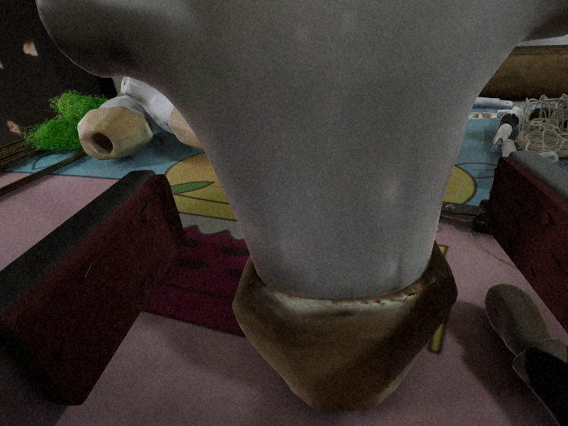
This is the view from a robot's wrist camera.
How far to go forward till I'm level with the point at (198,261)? 5.3 cm more.
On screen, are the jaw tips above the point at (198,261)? Yes.
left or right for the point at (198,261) Left, I think.
